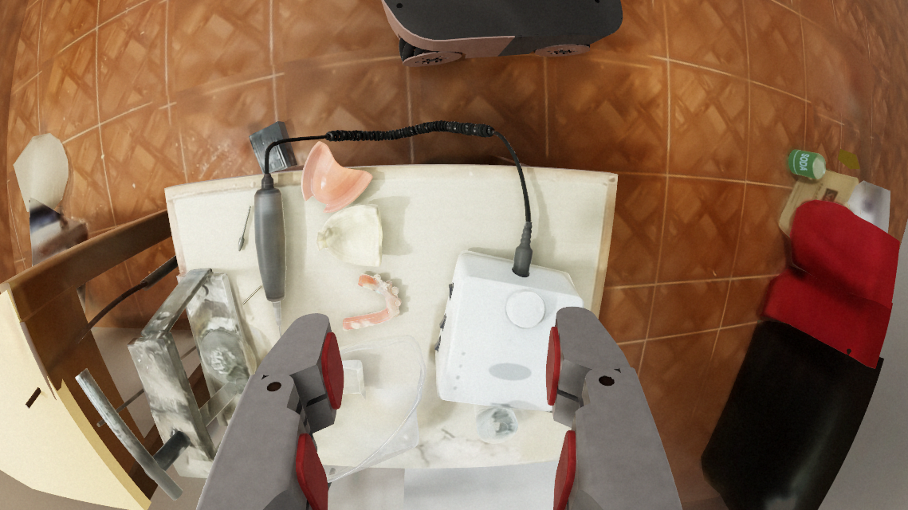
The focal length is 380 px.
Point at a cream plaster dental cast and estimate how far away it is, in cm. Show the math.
Location: (355, 245)
Opposite edges: (349, 207), (349, 262)
Apparent size = 262 - 207 = 55 px
Real size ≈ 4.9 cm
Distance from the camera = focal length * real size / apparent size = 380 * 4.9 / 55 = 33.9 cm
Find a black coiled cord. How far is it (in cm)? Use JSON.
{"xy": [438, 125], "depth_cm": 41.4}
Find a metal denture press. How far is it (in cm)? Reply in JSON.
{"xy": [189, 421], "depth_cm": 27.6}
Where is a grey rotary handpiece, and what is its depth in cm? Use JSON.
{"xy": [267, 241], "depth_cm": 32.0}
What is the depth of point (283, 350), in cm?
15.4
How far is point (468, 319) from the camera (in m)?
0.314
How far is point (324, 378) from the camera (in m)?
0.151
